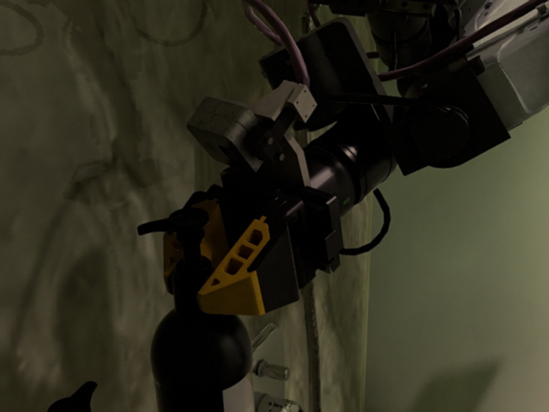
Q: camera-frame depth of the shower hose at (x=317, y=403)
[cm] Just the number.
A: 121.2
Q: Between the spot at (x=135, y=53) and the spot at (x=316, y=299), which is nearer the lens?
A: spot at (x=135, y=53)
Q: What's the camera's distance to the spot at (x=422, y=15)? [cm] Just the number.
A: 65.1
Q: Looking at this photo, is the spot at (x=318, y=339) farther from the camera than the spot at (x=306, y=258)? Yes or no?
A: Yes
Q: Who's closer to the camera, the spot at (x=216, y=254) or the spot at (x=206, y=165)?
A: spot at (x=216, y=254)
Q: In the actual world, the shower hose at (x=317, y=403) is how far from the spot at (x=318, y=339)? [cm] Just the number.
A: 12.4
